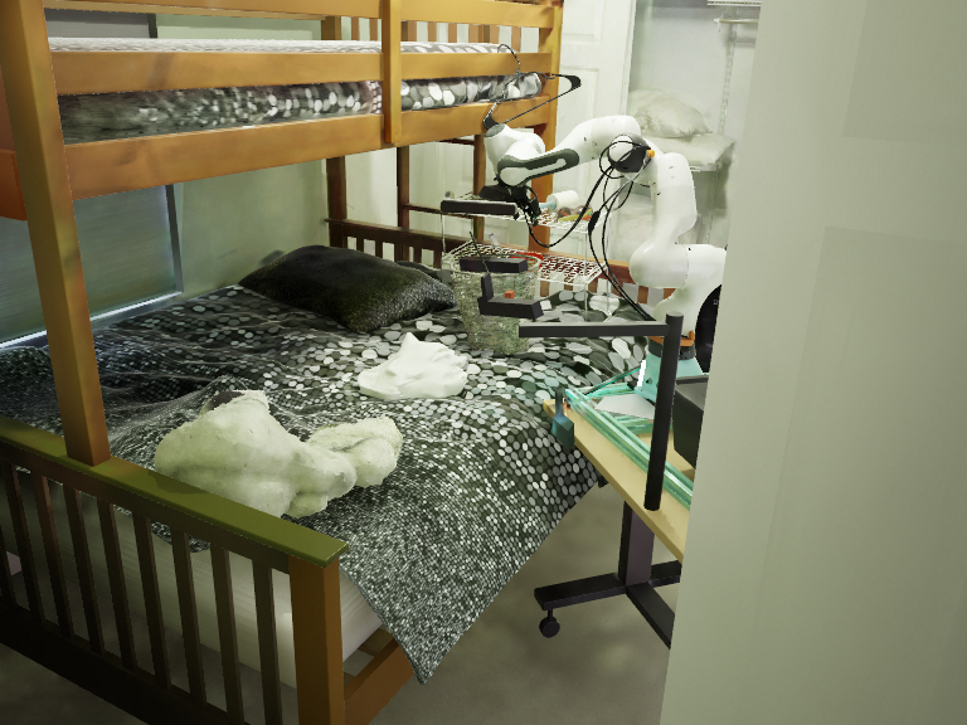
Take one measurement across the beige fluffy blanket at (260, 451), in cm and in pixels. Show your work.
Real size ≈ 42.2 cm
Endpoints: (170, 433), (383, 477)
Apparent size = √((383 − 170)² + (477 − 433)²) = 217 px
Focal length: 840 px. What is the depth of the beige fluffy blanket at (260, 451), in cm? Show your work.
Depth = focal length × real size ÷ apparent size = 840 × 42.2 ÷ 217 = 163.4 cm
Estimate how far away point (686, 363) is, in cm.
213.7
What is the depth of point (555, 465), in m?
2.209
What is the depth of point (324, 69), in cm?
195.9
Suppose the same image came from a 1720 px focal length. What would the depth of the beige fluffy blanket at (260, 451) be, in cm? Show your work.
Depth = focal length × real size ÷ apparent size = 1720 × 42.2 ÷ 217 = 334.5 cm
